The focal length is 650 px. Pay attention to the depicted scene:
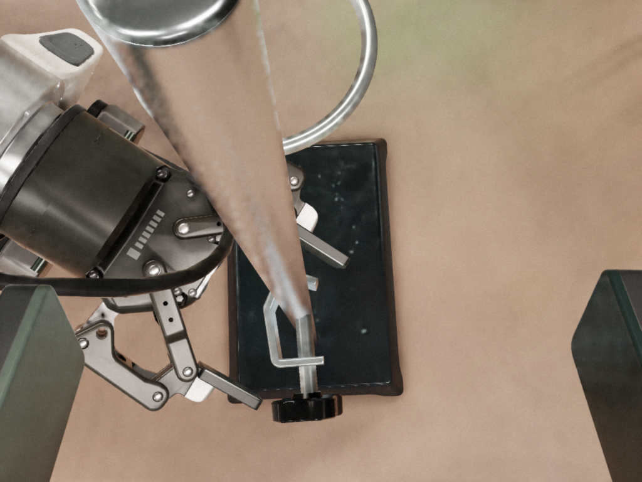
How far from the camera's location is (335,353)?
49.3cm

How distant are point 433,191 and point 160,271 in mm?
276

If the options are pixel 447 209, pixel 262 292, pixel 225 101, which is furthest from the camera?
pixel 447 209

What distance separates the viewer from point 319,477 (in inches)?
19.54

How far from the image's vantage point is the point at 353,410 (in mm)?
505

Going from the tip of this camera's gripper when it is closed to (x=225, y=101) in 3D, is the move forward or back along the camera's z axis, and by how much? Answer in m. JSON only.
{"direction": "back", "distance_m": 0.080}

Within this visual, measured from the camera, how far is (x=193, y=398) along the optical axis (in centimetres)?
34.6

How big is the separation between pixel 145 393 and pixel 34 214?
0.348 feet

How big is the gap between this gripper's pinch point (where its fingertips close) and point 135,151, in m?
0.231

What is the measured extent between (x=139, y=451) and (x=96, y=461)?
1.31 inches

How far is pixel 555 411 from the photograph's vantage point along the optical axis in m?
0.501

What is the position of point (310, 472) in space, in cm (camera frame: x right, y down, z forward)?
(-0.8, 17.7, 49.7)

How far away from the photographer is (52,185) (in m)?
0.296

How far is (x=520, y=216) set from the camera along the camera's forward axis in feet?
1.747

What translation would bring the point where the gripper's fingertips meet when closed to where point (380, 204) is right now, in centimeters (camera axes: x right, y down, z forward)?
(4.6, -3.4, 39.6)

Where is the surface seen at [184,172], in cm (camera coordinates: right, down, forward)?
(-7.2, -3.6, 34.3)

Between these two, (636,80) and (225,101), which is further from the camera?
(636,80)

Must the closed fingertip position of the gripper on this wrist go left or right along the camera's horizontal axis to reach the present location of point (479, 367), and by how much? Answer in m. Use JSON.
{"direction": "right", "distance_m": 0.124}

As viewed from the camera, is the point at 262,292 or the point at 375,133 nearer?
the point at 262,292

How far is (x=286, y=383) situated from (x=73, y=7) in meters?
0.375

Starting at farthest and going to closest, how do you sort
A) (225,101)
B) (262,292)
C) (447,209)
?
(447,209)
(262,292)
(225,101)

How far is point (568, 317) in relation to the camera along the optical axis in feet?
1.688

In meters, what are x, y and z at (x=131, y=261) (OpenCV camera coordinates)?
(-0.097, 0.010, 0.333)

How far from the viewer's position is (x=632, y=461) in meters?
0.093

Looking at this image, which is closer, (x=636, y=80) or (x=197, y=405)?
(x=197, y=405)

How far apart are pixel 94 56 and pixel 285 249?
0.314 meters

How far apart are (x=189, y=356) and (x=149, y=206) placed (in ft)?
0.265
